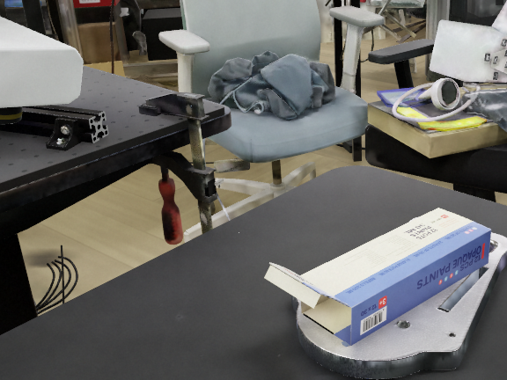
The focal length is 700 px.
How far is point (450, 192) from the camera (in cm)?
96.7
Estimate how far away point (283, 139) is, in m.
1.972
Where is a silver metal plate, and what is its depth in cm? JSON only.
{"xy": [426, 341], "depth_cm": 63.4}
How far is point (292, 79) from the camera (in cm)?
206.4
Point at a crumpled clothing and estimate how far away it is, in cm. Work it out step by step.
Pixel: (260, 88)
Edge pixels: (213, 74), (336, 94)
Size in the image = √((336 − 213)² + (94 − 74)²) = 125 px
True size ≈ 37.9 cm
Distance = focal length × true size / size in the image = 700 × 37.9 / 125 = 212.2 cm
